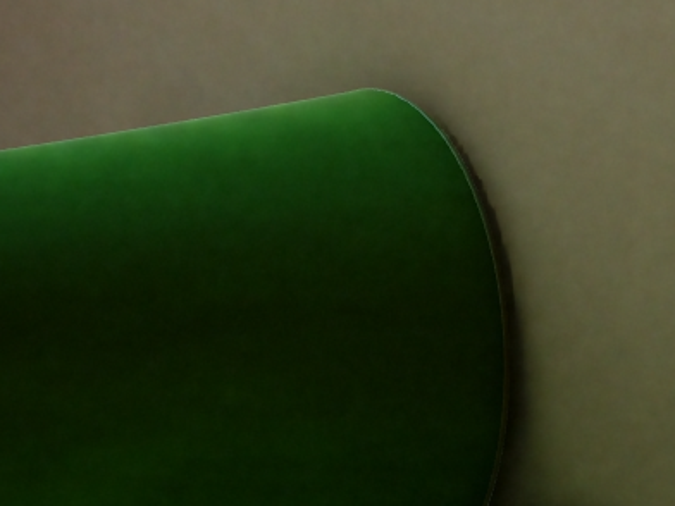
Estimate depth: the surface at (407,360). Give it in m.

Roughly 0.487 m.

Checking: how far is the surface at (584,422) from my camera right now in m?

Roughly 0.478 m.

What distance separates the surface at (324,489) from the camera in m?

Roughly 0.488 m.

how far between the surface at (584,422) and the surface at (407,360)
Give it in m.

Roughly 0.027 m.

